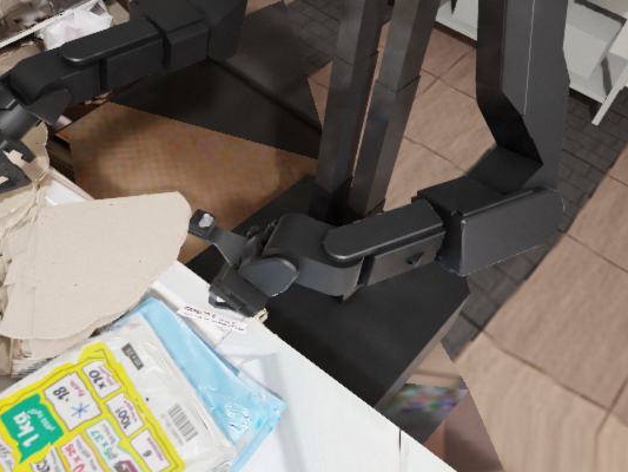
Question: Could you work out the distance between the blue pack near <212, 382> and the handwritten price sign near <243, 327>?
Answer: The distance is about 13.7 cm.

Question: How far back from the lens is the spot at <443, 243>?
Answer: 70.7 cm from the camera.

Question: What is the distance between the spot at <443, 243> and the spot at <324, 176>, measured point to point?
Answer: roughly 56.6 cm

